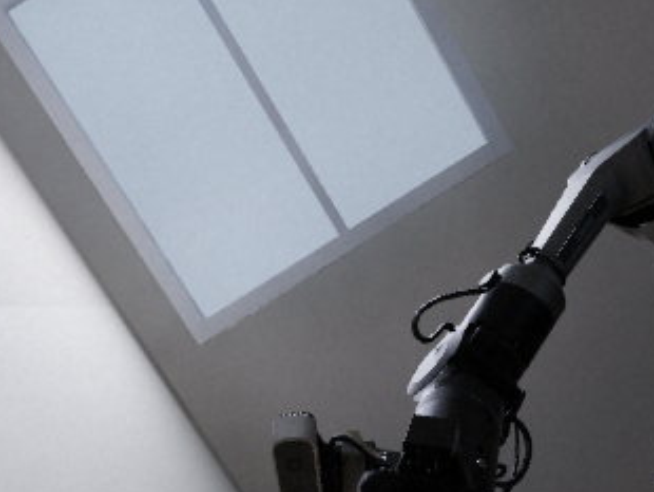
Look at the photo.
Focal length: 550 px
Can you tell how far pixel (309,311) is from the camera (feet)?
5.0
Find out if pixel (433,269) is farther than 3.3ft from the camera
Yes or no?
yes
How much distance lies between pixel (433,269) and pixel (625,277), point to point (feet)?
1.7
Let me know the depth of pixel (74,343). [feet]
4.0
Along the viewing direction, how far away is pixel (610,290) (feet)?
4.7
How far is pixel (7,250) from me, looking through this camera (feet)?
4.1
